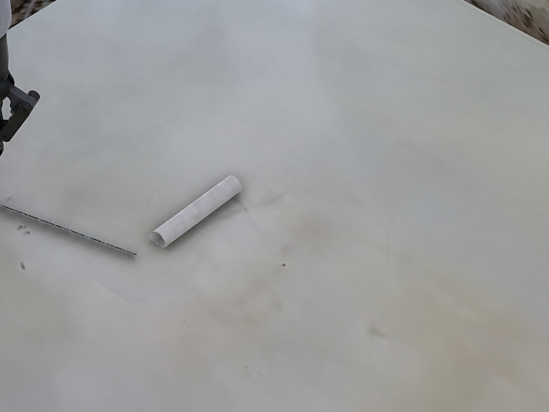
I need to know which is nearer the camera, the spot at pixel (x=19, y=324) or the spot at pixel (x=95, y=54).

The spot at pixel (x=19, y=324)

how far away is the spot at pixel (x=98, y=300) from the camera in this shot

5.0 ft

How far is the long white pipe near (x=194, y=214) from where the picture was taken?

5.2 ft

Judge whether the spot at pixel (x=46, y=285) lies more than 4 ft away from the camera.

Yes

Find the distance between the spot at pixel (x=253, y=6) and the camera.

6.0 ft

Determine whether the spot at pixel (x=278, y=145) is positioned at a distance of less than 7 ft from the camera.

Yes

